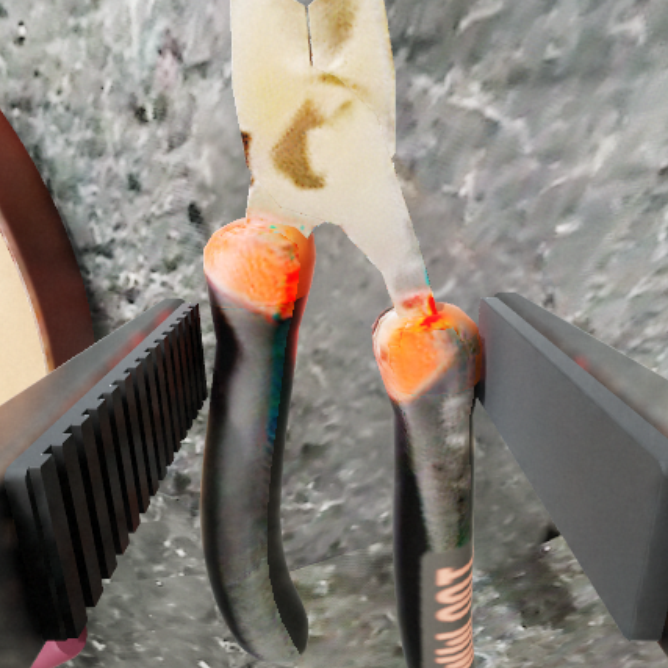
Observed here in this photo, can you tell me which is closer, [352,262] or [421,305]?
[421,305]

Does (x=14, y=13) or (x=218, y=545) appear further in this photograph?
(x=14, y=13)

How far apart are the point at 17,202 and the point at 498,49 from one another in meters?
0.129

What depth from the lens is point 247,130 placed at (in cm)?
8.8

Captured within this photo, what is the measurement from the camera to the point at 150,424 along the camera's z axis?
0.079 m

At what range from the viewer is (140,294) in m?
0.165

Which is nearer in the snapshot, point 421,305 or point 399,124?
point 421,305

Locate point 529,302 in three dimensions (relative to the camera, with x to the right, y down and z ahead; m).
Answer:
(0.035, -0.006, 0.098)

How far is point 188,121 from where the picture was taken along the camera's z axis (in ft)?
0.488

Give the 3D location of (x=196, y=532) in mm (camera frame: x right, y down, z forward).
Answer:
(-50, 73, 195)

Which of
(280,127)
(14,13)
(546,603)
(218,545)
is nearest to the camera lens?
(280,127)

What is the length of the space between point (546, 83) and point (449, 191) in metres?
0.036

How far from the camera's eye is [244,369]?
9.8 centimetres

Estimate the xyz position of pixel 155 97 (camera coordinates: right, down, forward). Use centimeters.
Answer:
(-4.8, -6.3, 14.6)

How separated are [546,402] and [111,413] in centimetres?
5.6

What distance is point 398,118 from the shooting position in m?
0.150

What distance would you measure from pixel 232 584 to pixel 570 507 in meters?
0.078

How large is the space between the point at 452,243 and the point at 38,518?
13.5 centimetres

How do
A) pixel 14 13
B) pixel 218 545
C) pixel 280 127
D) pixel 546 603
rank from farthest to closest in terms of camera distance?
1. pixel 546 603
2. pixel 14 13
3. pixel 218 545
4. pixel 280 127

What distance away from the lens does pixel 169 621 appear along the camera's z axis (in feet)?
0.690

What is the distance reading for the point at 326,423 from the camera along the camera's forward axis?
0.181m

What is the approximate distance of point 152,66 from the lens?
14.4 cm
